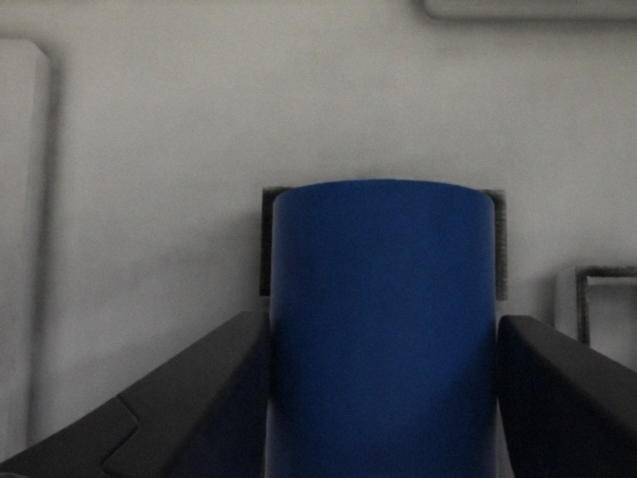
Q1. Depth estimate for the surface at column 567, row 281, please.
1. 13.3 cm
2. 44.6 cm
3. 24.3 cm
4. 7.3 cm
A1. 1. 13.3 cm

Q2. How far off is the surface at column 95, row 410 from whoever took this picture?
1. 7.3 cm
2. 21.6 cm
3. 12.6 cm
A2. 1. 7.3 cm

Q3. So how far is the surface at column 162, row 146 from the surface at column 567, row 281?
1. 7.8 cm
2. 3.9 cm
A3. 1. 7.8 cm

Q4. How much distance separates the camera from the surface at column 310, row 363?
1. 4.8 cm
2. 10.1 cm
A4. 2. 10.1 cm

